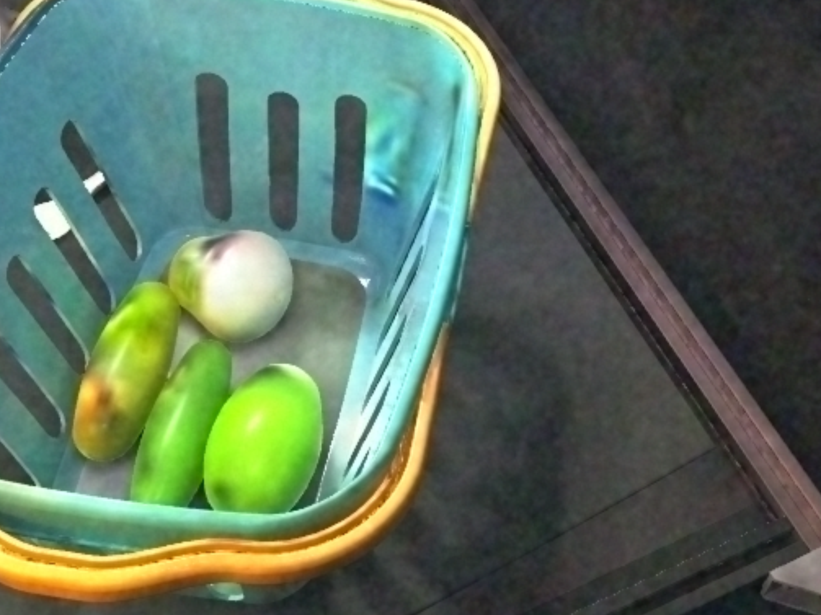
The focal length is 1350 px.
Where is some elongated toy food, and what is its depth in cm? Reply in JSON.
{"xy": [119, 379], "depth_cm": 54.5}
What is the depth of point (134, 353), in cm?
55.3
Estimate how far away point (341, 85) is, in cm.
57.4
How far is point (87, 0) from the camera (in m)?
0.541
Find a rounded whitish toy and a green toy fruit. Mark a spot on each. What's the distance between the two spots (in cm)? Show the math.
Rounded whitish toy: at (252, 269), depth ≈ 57.1 cm
Green toy fruit: at (250, 475), depth ≈ 51.8 cm
Offset in the image plane ≈ 8.1 cm
Depth offset = 57.1 - 51.8 = 5.3 cm
Total distance = √(offset in the image plane² + depth offset²) = √(8.1² + 5.3²) = 9.7 cm
